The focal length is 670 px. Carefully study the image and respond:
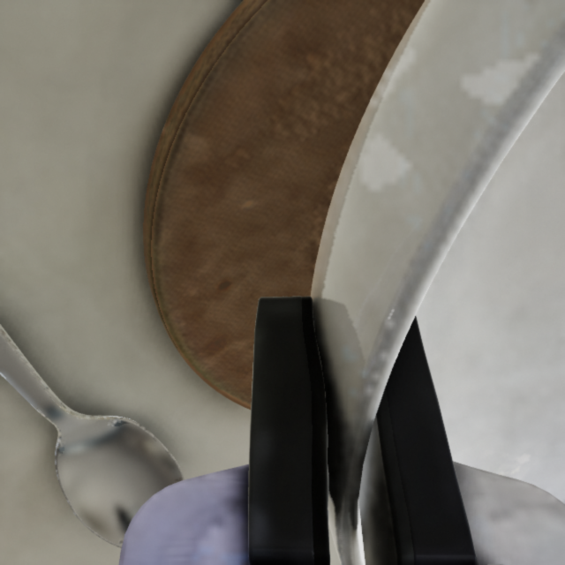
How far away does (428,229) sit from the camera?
0.06 m

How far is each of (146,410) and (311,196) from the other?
0.10 metres

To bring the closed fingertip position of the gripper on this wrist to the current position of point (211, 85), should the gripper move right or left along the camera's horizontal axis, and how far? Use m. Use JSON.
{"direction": "left", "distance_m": 0.023}

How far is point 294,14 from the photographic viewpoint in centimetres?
14.9

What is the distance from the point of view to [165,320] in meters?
0.19

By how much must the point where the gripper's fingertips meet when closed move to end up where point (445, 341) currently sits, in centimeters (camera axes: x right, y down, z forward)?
(2.7, 0.3, 4.7)

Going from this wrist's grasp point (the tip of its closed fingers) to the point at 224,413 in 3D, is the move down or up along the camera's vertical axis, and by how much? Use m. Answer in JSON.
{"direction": "down", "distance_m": 0.039}

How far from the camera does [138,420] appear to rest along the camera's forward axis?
229mm

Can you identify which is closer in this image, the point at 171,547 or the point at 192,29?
the point at 171,547

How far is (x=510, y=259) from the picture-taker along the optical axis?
0.448ft

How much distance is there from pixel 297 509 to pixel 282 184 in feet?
0.41

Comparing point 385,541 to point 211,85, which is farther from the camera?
point 211,85

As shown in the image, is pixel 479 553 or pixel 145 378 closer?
pixel 479 553

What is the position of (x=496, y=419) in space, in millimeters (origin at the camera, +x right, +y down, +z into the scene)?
(50, 32, 157)

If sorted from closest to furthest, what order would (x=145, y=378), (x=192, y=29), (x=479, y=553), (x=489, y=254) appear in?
(x=479, y=553)
(x=489, y=254)
(x=192, y=29)
(x=145, y=378)

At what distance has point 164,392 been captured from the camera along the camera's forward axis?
0.739ft

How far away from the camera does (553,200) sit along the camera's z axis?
0.432ft

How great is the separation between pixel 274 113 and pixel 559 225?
0.07 meters

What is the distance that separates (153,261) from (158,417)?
7.6cm

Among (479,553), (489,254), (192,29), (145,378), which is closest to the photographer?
(479,553)

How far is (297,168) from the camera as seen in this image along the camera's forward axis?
17.5 cm

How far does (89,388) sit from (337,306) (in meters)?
0.16

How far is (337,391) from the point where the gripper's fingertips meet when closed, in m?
0.02

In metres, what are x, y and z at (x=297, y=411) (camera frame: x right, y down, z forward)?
(0.002, 0.014, 0.070)

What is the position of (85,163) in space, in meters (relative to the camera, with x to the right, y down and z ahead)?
(-0.049, -0.029, 0.164)

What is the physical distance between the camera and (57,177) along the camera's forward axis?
16.4cm

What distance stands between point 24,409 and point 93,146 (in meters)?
0.09
